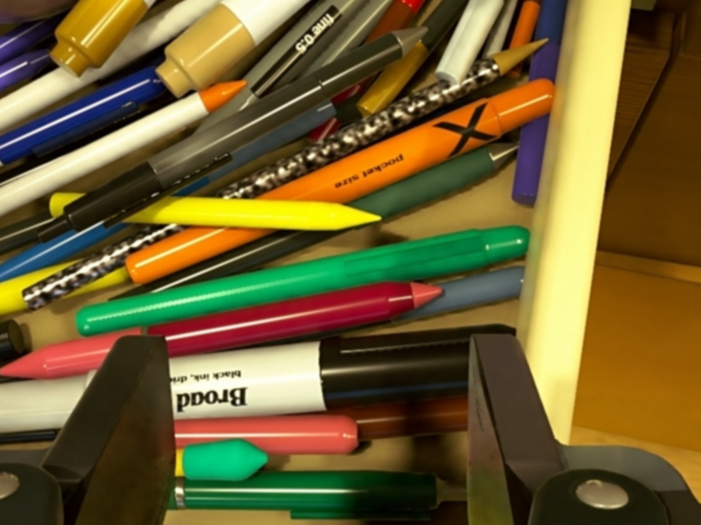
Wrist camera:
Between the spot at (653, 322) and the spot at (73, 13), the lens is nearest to the spot at (73, 13).
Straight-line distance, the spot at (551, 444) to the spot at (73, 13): 22.7 centimeters.
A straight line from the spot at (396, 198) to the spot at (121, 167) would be 9.1 centimeters long.
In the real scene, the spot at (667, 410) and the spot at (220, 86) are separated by 76.0 centimeters, point to point.
